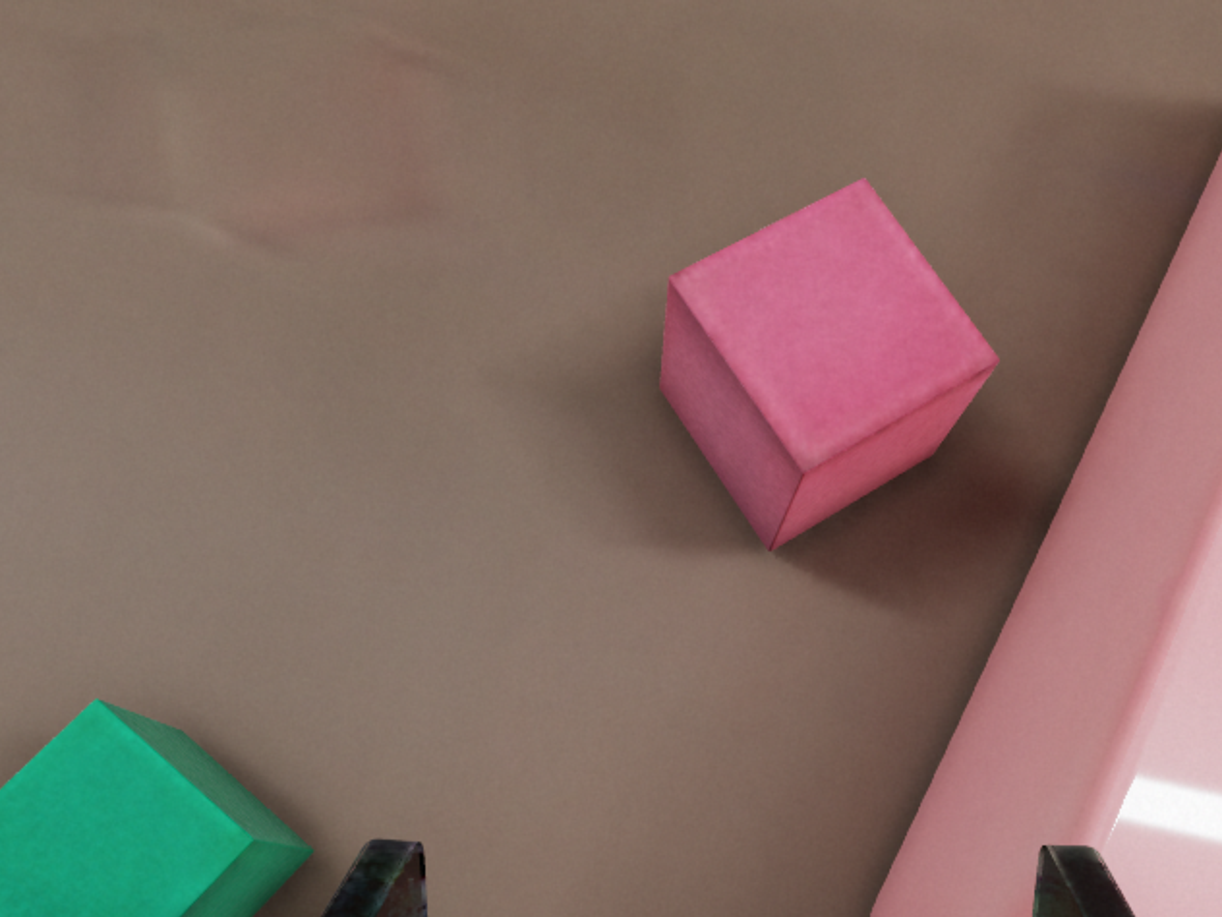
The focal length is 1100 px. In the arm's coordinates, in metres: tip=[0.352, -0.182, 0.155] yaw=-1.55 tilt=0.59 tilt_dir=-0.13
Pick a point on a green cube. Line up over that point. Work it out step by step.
Green cube: at (60, 848)
Spot straight below the gripper: (683, 880)
Offset right in the image ≈ -0.136 m
Offset up in the image ≈ 0.006 m
Image right, in the arm's axes = (cos(yaw), sin(yaw)) = (cos(-1.55), sin(-1.55)) = (0.021, -1.000)
Image up, in the arm's axes = (-sin(yaw), cos(yaw)) = (1.000, 0.021)
Move = offset right × image right + offset up × image up = -0.136 × (0.021, -1.000) + 0.006 × (1.000, 0.021) = (0.003, 0.136) m
Goal = tip + move = (0.352, -0.182) + (0.003, 0.136) = (0.355, -0.046) m
Length of the move = √(0.003² + 0.136²) = 0.136 m
Already lined up (within 0.02 m)? 0.136 ≥ 0.02, so no
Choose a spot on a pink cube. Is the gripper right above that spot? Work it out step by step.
Pink cube: at (770, 343)
Spot straight below the gripper: (683, 880)
Offset right in the image ≈ 0.017 m
Offset up in the image ≈ 0.127 m
Image right, in the arm's axes = (cos(yaw), sin(yaw)) = (cos(-1.55), sin(-1.55)) = (0.021, -1.000)
Image up, in the arm's axes = (-sin(yaw), cos(yaw)) = (1.000, 0.021)
Move = offset right × image right + offset up × image up = 0.017 × (0.021, -1.000) + 0.127 × (1.000, 0.021) = (0.127, -0.014) m
Goal = tip + move = (0.352, -0.182) + (0.127, -0.014) = (0.479, -0.196) m
Length of the move = √(0.127² + (-0.014)²) = 0.128 m
Lined up (within 0.02 m)? 0.128 ≥ 0.02, so no
